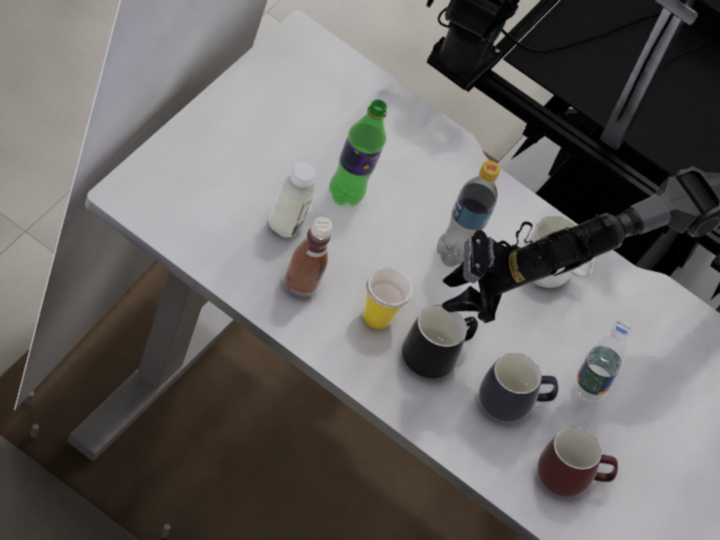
(1) What depth does the camera see the nested yellow cup located at (386, 278) at? (Unit: m) Just the number.
Solution: 4.57
(2) Distance of the spot at (22, 136) from the lens? (Unit: m) Just the number.
Solution: 5.55
(3) Please report the distance between the lens and the cola bottle located at (473, 197). (Unit: m) Just the number.
Solution: 4.56
(4) Can you tell how far the red cup located at (583, 456) is from the camera? (Unit: m) Just the number.
Solution: 4.51
